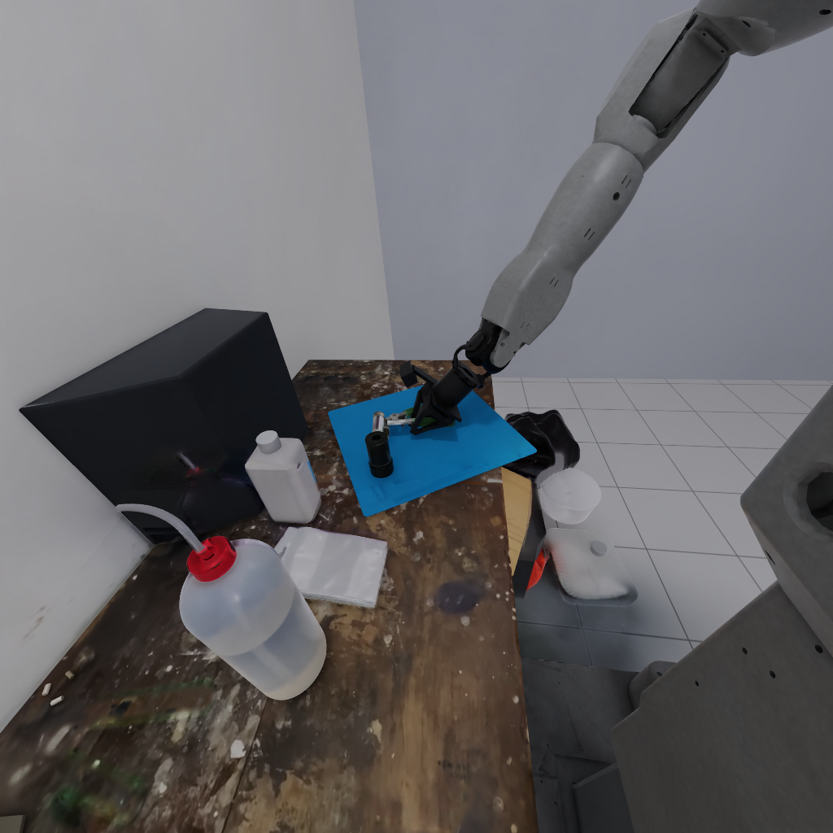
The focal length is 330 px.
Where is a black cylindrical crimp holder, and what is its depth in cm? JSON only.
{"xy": [381, 468], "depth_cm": 58.5}
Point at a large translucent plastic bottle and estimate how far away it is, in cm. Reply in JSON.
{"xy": [281, 660], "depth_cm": 30.1}
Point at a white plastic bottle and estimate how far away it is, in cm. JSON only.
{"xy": [287, 488], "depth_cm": 47.7}
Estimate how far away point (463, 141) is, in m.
1.533
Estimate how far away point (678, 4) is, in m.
1.220
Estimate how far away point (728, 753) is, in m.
0.248
